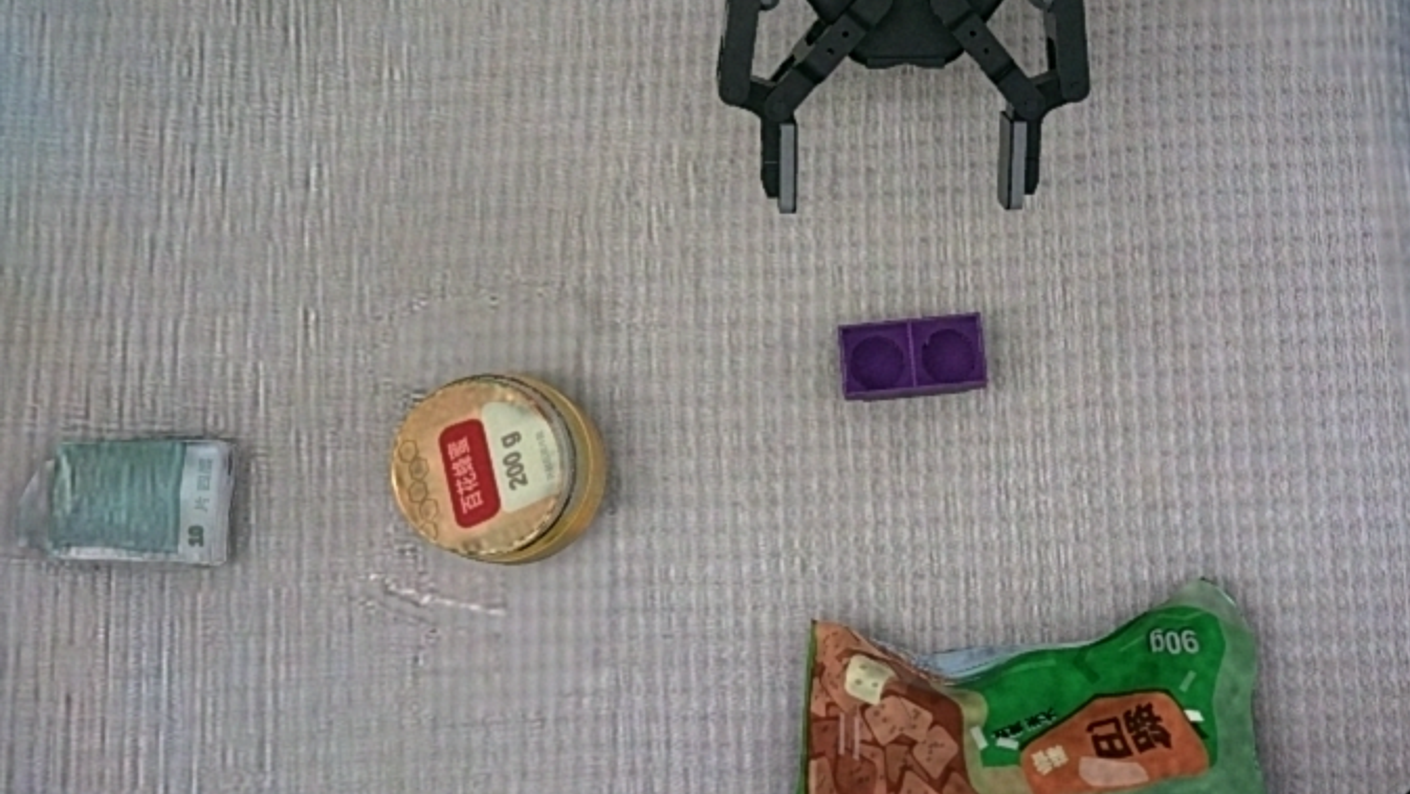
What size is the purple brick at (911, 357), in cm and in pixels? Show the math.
Actual size ≈ 6.4 cm
Edge pixels: (840, 364), (984, 351)
Apparent size = √((984 − 840)² + (364 − 351)²) = 145 px
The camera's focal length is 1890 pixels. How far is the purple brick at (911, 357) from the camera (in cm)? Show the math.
Distance from the camera = focal length × actual size ÷ apparent size = 1890 × 6.4 ÷ 145 = 83.4 cm
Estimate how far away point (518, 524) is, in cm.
78.4
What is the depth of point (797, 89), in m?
0.74
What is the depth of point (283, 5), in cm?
92.1
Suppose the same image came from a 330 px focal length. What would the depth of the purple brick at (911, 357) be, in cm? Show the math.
Distance from the camera = focal length × actual size ÷ apparent size = 330 × 6.4 ÷ 145 = 14.6 cm
